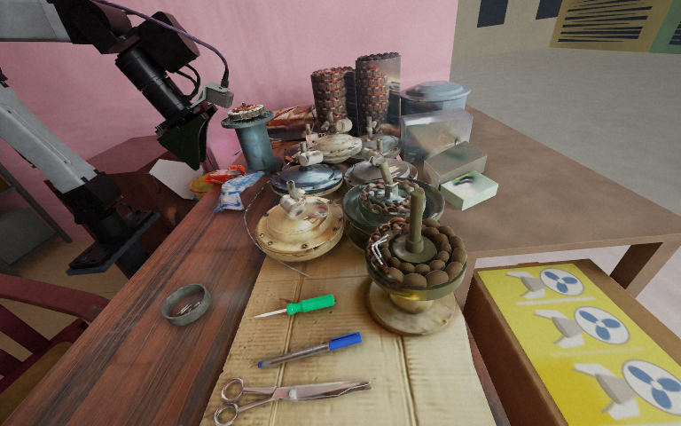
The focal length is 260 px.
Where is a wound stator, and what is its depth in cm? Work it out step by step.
Pixel: (412, 245)
Edge pixels: (385, 223), (453, 290)
Size in pixels = sqrt((453 - 385)^2 + (290 - 223)^2) = 95 px
Physical size ≈ 12.7 cm
Depth = focal length * physical size / size in pixels = 260 * 12.7 / 95 = 34.8 cm
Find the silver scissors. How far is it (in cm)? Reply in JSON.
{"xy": [320, 390], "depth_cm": 30.5}
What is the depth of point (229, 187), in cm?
67.3
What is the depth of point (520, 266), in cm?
61.1
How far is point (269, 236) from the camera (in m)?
0.50
